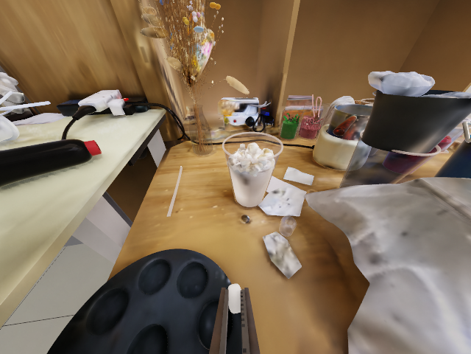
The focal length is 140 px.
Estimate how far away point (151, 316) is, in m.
0.148
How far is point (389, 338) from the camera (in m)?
0.117
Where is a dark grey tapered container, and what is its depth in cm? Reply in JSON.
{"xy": [436, 122], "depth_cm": 16.5}
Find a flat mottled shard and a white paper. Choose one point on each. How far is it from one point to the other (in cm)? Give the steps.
Flat mottled shard: pixel (291, 264), depth ~ 19.0 cm
White paper: pixel (291, 204), depth ~ 26.5 cm
Offset across the image ~ 7.3 cm
Depth offset = 26.5 - 19.0 = 7.5 cm
Straight-line distance = sqrt(offset across the image**2 + depth offset**2) = sqrt(7.3**2 + 7.5**2) = 10.5 cm
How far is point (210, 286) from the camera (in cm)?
16.7
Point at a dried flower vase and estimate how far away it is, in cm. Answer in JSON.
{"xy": [200, 46], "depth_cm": 29.1}
